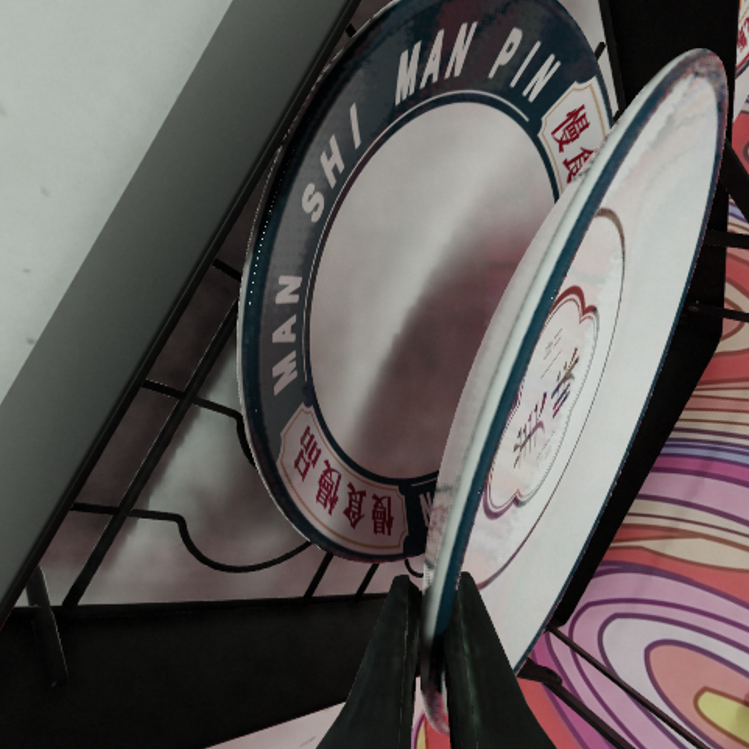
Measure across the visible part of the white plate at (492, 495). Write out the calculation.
Actual size ~ 13.5 cm
Opposite edges: (426, 718), (694, 48)
Size in pixels = sqrt((694 - 426)**2 + (718 - 48)**2) = 722 px
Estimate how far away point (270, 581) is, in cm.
21.1
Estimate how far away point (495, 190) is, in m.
0.176
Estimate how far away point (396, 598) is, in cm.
8.7
